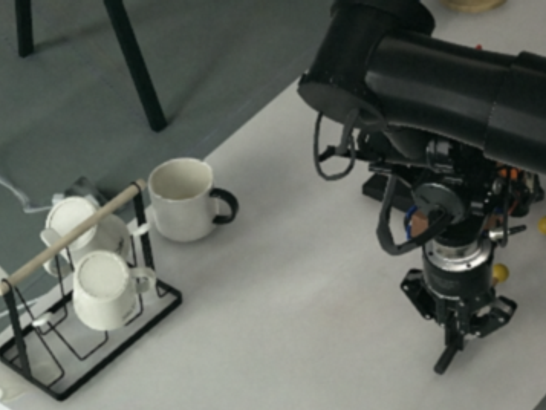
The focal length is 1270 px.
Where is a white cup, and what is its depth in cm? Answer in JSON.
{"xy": [179, 195], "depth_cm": 173.2}
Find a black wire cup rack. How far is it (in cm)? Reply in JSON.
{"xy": [19, 335], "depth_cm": 149.8}
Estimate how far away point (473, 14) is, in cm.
193.7
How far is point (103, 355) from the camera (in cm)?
157.6
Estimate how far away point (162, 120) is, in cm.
305.1
